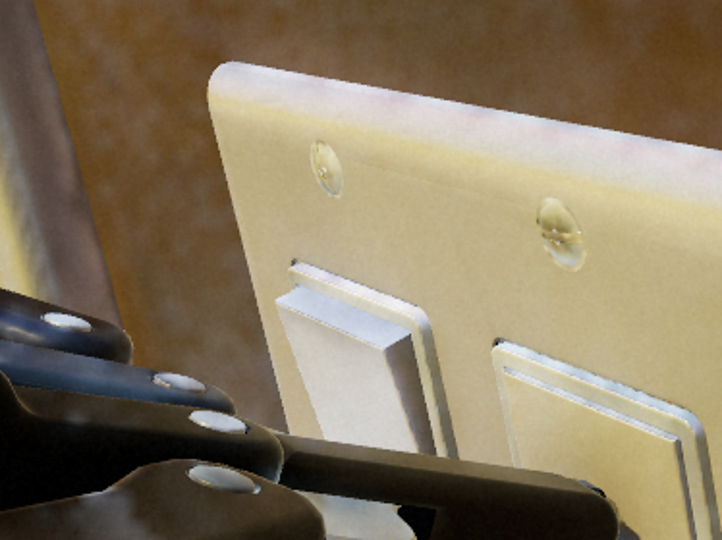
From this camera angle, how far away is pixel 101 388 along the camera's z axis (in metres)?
0.140

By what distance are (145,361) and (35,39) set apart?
0.063 m

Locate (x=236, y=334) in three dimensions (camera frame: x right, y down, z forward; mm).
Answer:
(-20, 10, 257)

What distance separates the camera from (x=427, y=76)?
0.179 metres

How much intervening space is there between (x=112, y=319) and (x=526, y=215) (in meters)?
0.160

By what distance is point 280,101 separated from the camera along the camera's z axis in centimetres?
20.1

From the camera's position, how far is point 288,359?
0.738ft

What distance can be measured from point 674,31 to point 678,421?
36 millimetres

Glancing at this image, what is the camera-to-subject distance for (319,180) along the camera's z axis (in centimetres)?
19.6

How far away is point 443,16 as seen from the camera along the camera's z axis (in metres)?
0.172

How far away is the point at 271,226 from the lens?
21.4cm

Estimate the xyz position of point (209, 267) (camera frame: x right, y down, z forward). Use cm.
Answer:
(-2.4, -0.1, 25.7)

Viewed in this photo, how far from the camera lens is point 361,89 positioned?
0.624ft

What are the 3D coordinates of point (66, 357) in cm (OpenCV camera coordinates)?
(-2.6, 0.8, 14.6)

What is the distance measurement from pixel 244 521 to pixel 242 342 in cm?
14.8

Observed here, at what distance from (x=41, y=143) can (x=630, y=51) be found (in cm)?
16.7

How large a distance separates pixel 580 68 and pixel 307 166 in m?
0.053

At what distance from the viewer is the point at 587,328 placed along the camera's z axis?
0.157 meters
